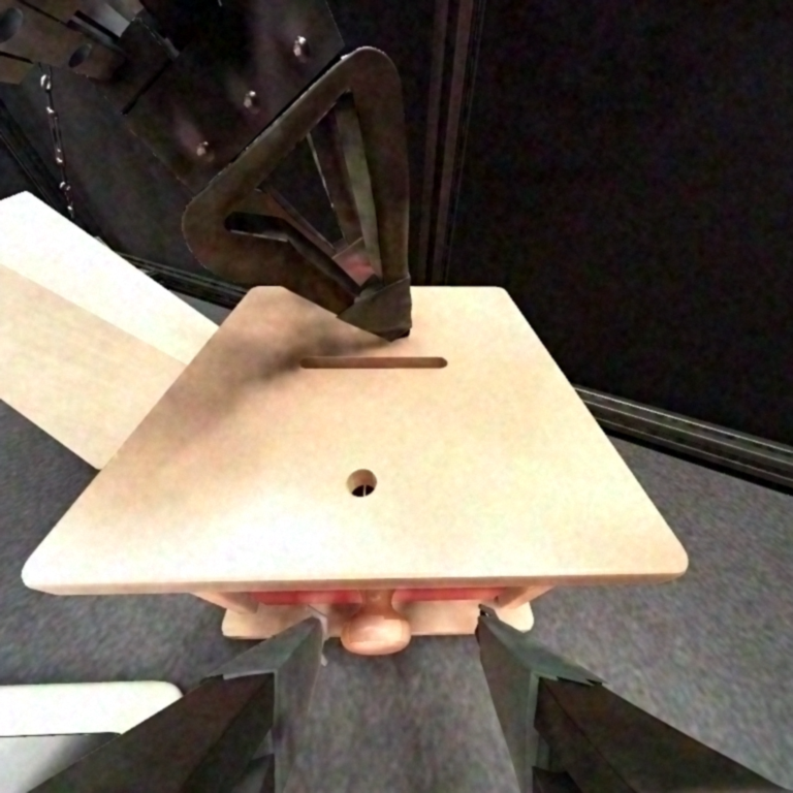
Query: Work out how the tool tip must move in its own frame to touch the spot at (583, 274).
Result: 0.136 meters right / 0.180 meters up / 0.090 meters forward.
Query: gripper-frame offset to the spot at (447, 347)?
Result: 0.020 meters right / 0.100 meters up / 0.017 meters forward.
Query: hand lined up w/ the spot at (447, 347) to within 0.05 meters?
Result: No.
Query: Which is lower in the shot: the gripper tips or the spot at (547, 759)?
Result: The spot at (547, 759).
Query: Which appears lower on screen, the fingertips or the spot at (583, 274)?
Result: The fingertips.
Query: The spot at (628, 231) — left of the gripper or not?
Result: No.
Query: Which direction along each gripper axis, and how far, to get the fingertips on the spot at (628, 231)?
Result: 0.148 meters right / 0.193 meters up / 0.063 meters forward.
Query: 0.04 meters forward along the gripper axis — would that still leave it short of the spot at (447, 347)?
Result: No.
